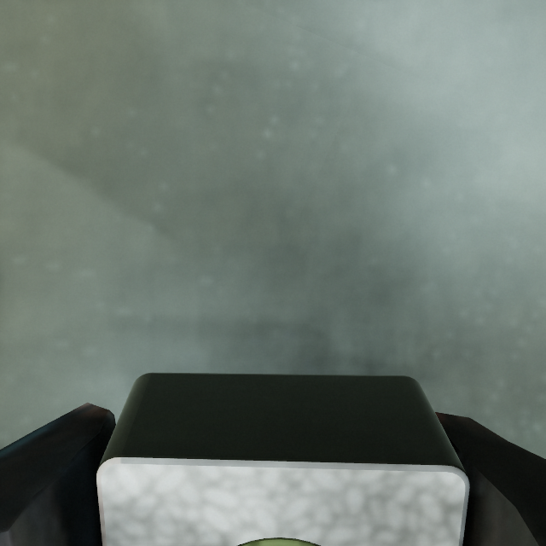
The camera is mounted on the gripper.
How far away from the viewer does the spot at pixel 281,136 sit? 0.111 meters
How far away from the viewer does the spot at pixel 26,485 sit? 0.061 meters
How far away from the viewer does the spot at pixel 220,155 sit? 0.112 meters
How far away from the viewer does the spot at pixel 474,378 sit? 0.124 meters
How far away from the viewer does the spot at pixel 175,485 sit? 0.063 meters
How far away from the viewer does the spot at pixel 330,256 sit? 0.117 meters
